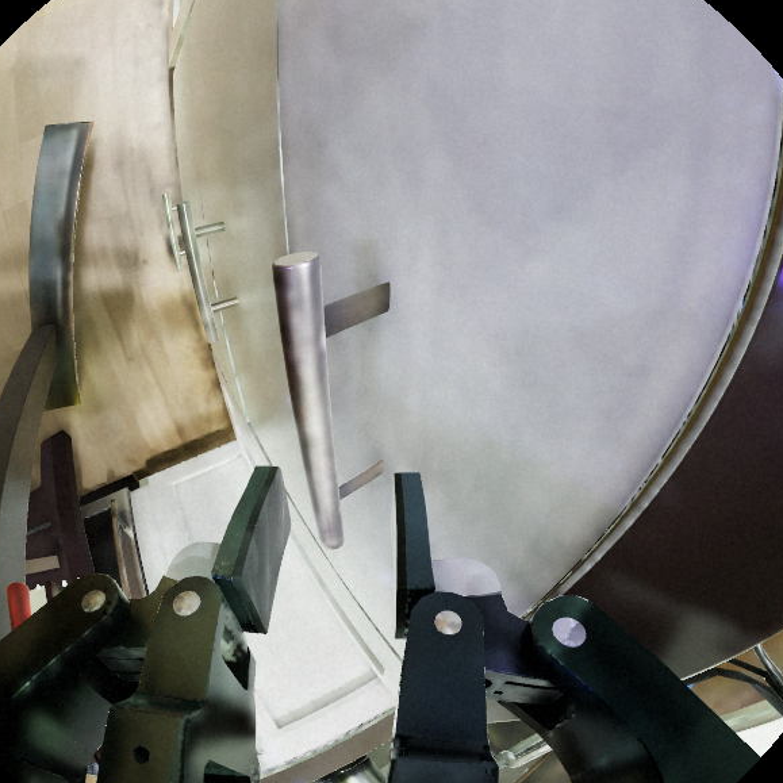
How far ahead along the tool axis is the point at (372,533) from the TCP (cm)?
7.6 cm.
How far would my fingertips travel in a straight line to get to the point at (400,376) (cm)?
About 4.3 cm.
how much do we shift the wrist sideways to center the fingers on the point at (437,264)
(in cm)
2.5 cm to the right.
How far forward, along the gripper's axis, is the point at (437,264) from the tips of the jaws (cm)?
1.3 cm more.
left/right distance from the fingertips to the point at (372,533)
(in cm)
Estimate: 0.7 cm to the right.
